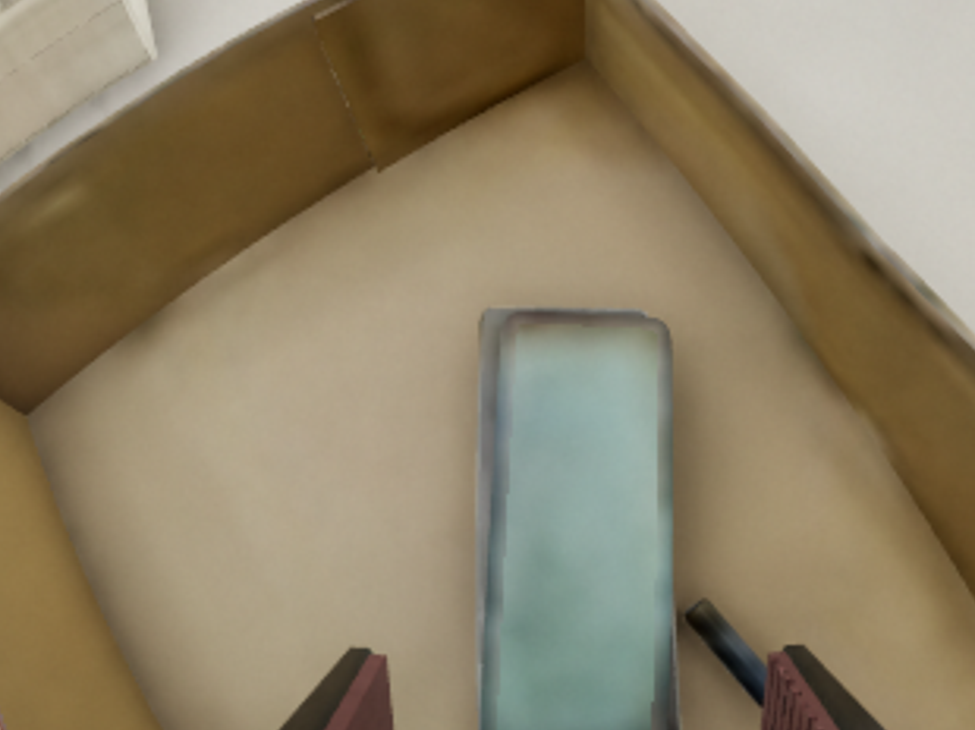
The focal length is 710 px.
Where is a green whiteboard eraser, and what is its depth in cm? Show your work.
Pixel: (605, 596)
Endpoints: (474, 536), (673, 536)
Span in pixels = 673 - 474 = 199 px
Real span ≈ 4.5 cm
Distance from the camera = focal length × real span / span in pixels = 710 × 4.5 / 199 = 16.1 cm
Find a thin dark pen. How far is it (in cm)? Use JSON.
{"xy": [743, 662], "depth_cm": 16.5}
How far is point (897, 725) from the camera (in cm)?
16.7
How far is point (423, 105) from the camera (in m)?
0.200
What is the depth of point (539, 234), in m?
0.206
